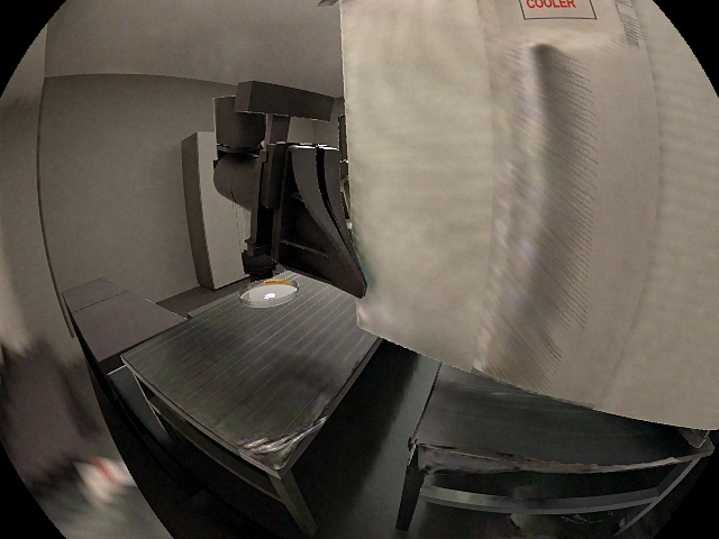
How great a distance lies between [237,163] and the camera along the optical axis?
24.1cm

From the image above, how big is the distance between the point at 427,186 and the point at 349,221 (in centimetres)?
95.3

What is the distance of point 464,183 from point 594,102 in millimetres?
87

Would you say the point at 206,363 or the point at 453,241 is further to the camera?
the point at 206,363

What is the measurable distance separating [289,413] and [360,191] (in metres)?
0.174

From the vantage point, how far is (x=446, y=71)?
0.125m

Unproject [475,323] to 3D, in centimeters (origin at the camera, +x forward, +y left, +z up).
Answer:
(16.0, -7.3, -3.4)

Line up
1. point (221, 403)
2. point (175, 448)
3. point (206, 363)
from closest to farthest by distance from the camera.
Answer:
point (221, 403), point (206, 363), point (175, 448)

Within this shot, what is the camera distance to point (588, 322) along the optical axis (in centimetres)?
10.7

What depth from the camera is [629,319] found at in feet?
0.301

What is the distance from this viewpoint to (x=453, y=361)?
179 millimetres

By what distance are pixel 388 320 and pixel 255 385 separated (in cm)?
12.7

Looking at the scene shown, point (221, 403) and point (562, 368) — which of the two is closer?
point (562, 368)

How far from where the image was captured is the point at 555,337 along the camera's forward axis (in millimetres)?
121

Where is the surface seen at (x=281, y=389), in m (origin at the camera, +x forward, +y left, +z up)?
(0.208, 0.065, -0.100)

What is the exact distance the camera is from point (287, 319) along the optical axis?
329 mm

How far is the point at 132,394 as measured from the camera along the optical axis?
1.139ft

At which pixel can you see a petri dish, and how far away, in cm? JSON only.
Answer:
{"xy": [256, 299], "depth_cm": 38.7}
